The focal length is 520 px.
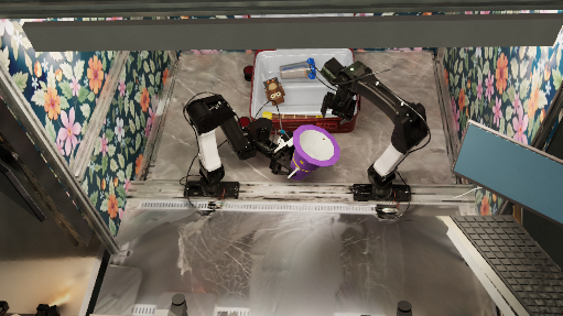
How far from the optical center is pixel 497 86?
158.4cm

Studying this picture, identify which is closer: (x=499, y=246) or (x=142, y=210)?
(x=499, y=246)

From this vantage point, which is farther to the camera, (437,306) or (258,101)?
(258,101)

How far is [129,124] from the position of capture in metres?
1.942

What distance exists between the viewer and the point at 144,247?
68.69 inches

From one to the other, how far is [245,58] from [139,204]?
0.838 m

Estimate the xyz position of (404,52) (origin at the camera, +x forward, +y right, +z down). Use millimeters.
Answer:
(2271, 543, -465)

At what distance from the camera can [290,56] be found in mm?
2177

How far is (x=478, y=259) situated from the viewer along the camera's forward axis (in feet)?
4.209

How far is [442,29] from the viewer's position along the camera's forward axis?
3.140ft

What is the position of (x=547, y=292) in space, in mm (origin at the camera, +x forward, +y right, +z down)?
(1196, 615, 311)

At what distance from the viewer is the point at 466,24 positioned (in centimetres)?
94.6

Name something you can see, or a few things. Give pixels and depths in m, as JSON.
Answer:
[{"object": "clear container", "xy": [291, 69], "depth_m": 2.130}, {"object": "purple cone", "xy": [307, 138], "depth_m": 1.741}, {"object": "owl", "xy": [272, 89], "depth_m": 2.062}]

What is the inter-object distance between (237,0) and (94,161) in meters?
0.927

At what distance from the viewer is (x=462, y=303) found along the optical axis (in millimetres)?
1557

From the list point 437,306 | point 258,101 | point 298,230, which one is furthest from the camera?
point 258,101

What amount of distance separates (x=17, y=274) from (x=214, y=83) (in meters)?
1.056

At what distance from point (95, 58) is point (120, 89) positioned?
22.4 centimetres
